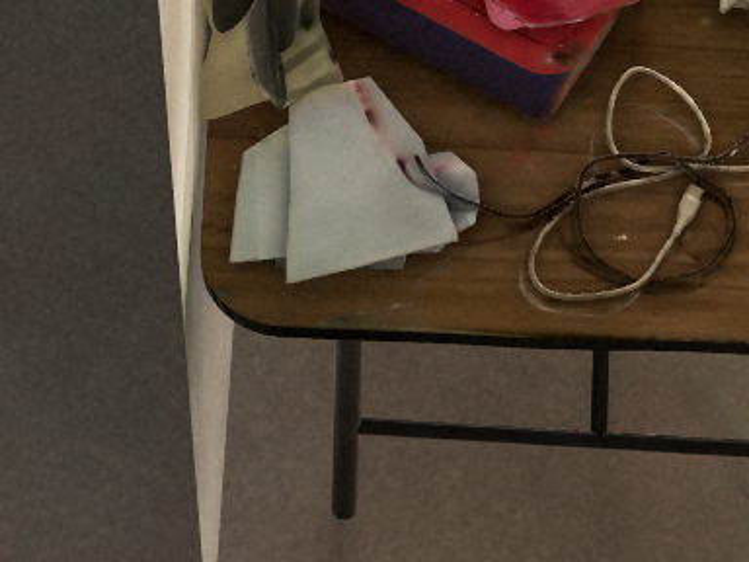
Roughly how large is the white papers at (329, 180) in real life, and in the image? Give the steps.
True size ~ 16.4 cm
Edges: (236, 193), (464, 162)
Apparent size = sqrt((464 - 236)**2 + (193 - 162)**2) = 230 px
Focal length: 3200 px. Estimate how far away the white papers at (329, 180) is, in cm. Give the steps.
Distance from the camera = focal length * true size / apparent size = 3200 * 16.4 / 230 = 228.2 cm
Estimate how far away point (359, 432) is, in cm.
277.8
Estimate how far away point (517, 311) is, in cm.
226.4
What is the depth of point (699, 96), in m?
2.349
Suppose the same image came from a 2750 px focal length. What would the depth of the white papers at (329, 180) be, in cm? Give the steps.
Distance from the camera = focal length * true size / apparent size = 2750 * 16.4 / 230 = 196.1 cm
